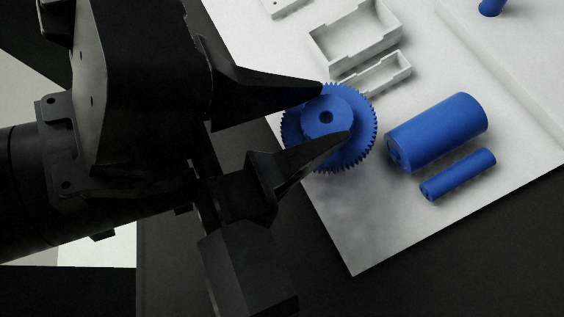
(1) Give me the depth of the thin blue cylinder seen at (x=460, y=177). In inches, please. Format: JSON
Solution: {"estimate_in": 8.7}
(2) Estimate depth: the thick blue cylinder seen at (x=412, y=155). In inches, please. Format: JSON
Solution: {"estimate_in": 8.4}
(3) Give me the depth of point (x=117, y=255). In inches, please. Format: JSON
Solution: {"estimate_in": 35.4}
(4) What's the distance to point (x=219, y=60) from the camera position? In inches, please. Format: JSON
Solution: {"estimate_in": 6.9}
(5) How far away does point (x=349, y=282) sit from the point where this was shot? In inches, please. Format: JSON
Solution: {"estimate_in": 9.1}
(6) Order point (x=172, y=163) and point (x=480, y=45) by distance to the camera: which is closest? Format: JSON
Solution: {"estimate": "point (x=172, y=163)"}
(7) how far away is point (x=78, y=238) from the camera in this shot
In inches, please. Format: JSON
Solution: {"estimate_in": 5.9}
